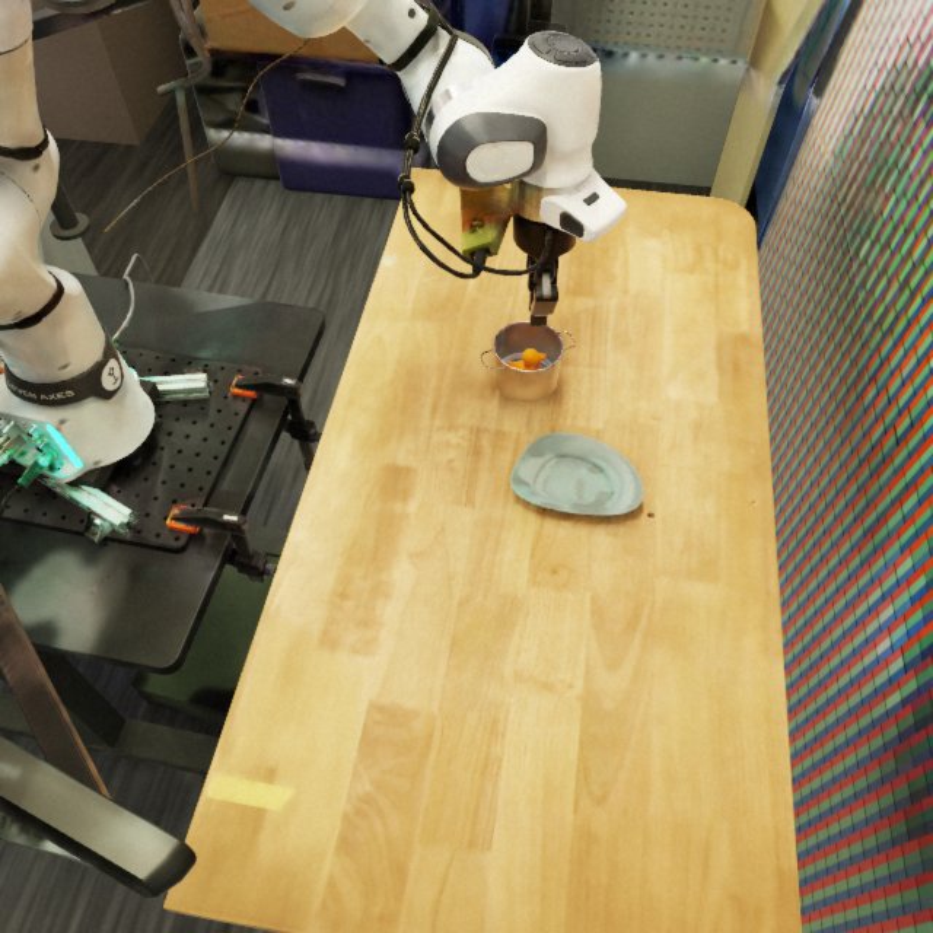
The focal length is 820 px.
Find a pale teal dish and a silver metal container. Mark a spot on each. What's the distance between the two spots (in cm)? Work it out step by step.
Pale teal dish: pixel (589, 465), depth ≈ 108.4 cm
Silver metal container: pixel (515, 341), depth ≈ 117.5 cm
Offset in the image plane ≈ 20.0 cm
Depth offset = 117.5 - 108.4 = 9.1 cm
Straight-line distance = √(offset in the image plane² + depth offset²) = √(20.0² + 9.1²) = 22.0 cm
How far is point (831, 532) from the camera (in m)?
1.41
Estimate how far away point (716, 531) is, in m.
1.03
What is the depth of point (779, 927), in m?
0.78
